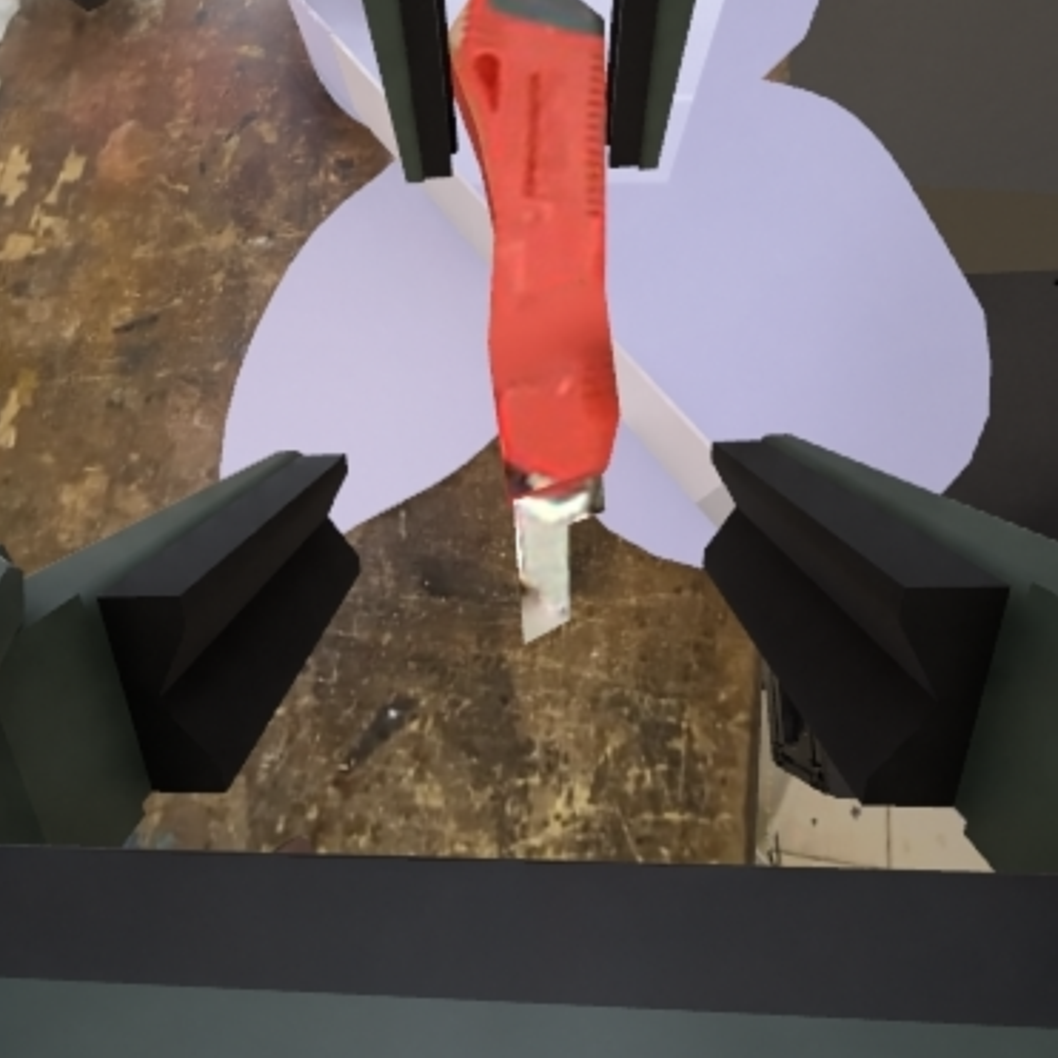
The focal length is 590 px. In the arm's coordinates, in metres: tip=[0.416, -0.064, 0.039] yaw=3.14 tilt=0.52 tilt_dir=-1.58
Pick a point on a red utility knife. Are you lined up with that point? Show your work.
Red utility knife: pixel (540, 340)
Where the gripper would land: (527, 532)
Error right in the image: about 0.004 m
Error up in the image: about 0.046 m
Image right, in the arm's axes = (cos(yaw), sin(yaw)) = (cos(3.14), sin(3.14)) = (-1.000, 0.002)
Image up, in the arm's axes = (-sin(yaw), cos(yaw)) = (-0.002, -1.000)
Move = error right * image right + error up * image up = 0.004 * (-1.000, 0.002) + 0.046 * (-0.002, -1.000) = (-0.004, -0.046) m
New position = tip + move = (0.416, -0.064) + (-0.004, -0.046) = (0.412, -0.110) m
Length of the move = sqrt((-0.004)^2 + (-0.046)^2) = 0.046 m
Lined up (within 0.02 m)? 0.046 >= 0.02, so no
